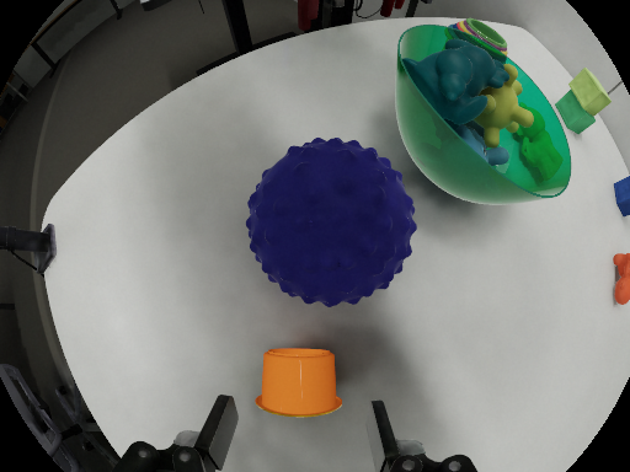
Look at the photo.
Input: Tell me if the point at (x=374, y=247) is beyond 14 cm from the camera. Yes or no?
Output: no
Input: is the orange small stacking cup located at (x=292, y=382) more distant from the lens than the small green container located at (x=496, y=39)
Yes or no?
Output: no
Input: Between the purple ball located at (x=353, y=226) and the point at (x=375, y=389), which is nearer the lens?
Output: purple ball located at (x=353, y=226)
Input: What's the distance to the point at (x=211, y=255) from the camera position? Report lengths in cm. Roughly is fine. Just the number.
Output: 16
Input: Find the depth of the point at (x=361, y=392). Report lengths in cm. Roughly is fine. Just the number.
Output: 14
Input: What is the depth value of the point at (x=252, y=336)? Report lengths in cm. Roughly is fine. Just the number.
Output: 15
